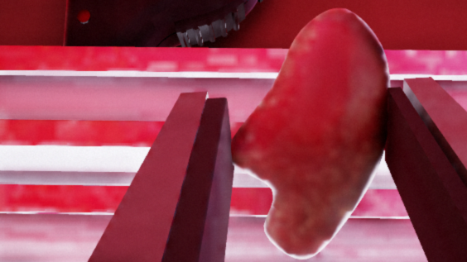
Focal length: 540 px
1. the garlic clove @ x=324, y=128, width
About 0.8 inches.
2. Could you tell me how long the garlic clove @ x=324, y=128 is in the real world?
About 1.2 inches.
